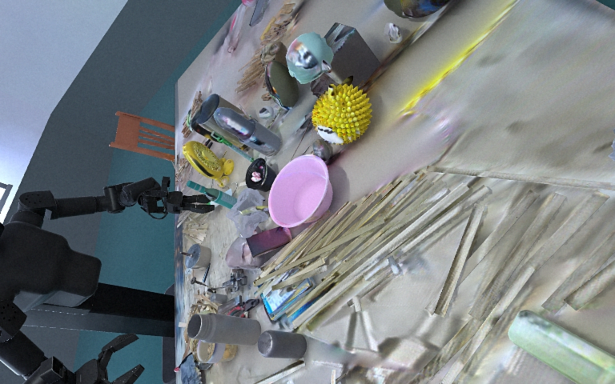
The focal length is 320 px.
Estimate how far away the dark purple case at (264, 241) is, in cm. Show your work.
Actual span ≈ 14.3 cm
Endpoints: (249, 248), (289, 231)
Span in the image = √((289 − 249)² + (248 − 231)²) = 43 px
Depth = focal length × actual span / span in the image = 320 × 14.3 / 43 = 106.4 cm
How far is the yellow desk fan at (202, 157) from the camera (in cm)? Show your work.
Actual span ≈ 23.1 cm
Endpoints: (183, 144), (229, 175)
Span in the image = √((229 − 183)² + (175 − 144)²) = 55 px
Depth = focal length × actual span / span in the image = 320 × 23.1 / 55 = 134.4 cm
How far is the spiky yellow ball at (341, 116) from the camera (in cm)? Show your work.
Actual span ≈ 18.4 cm
Endpoints: (341, 84), (341, 144)
Span in the image = 144 − 84 = 60 px
Depth = focal length × actual span / span in the image = 320 × 18.4 / 60 = 98.1 cm
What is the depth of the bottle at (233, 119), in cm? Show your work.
Actual span ≈ 14.6 cm
Endpoints: (221, 107), (250, 136)
Span in the image = √((250 − 221)² + (136 − 107)²) = 41 px
Depth = focal length × actual span / span in the image = 320 × 14.6 / 41 = 114.0 cm
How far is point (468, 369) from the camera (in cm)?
61.8
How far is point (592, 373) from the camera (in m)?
0.472
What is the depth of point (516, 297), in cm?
61.4
